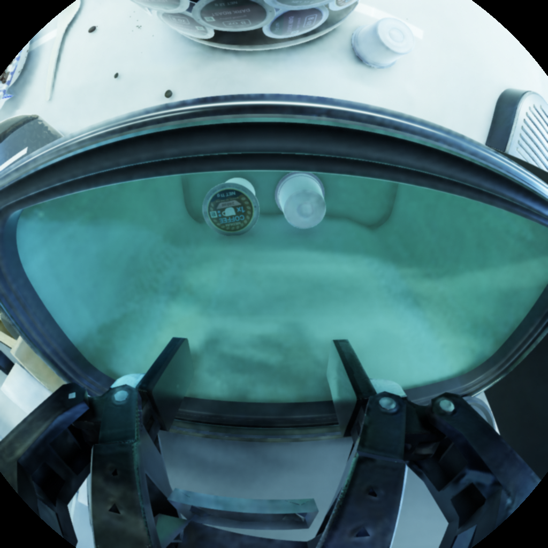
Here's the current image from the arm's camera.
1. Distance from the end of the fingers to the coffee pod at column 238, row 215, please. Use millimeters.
I estimate 127mm.
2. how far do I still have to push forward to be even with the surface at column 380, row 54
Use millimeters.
About 74mm along the axis.
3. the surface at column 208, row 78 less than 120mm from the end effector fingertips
No.
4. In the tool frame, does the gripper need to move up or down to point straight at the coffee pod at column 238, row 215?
It's up.
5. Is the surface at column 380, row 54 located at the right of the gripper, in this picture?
Yes.
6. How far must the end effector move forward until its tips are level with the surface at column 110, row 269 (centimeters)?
Still 1.7cm.
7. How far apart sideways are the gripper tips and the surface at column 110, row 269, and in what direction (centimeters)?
Just about 8.8cm to the left.
